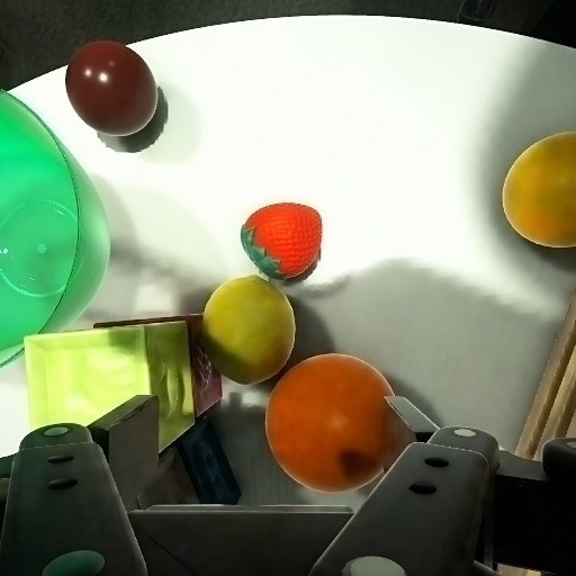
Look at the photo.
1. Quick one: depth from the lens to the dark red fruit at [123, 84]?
roughly 25.0 cm
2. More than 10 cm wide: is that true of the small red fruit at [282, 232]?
no
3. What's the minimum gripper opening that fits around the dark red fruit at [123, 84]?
roughly 5.1 cm
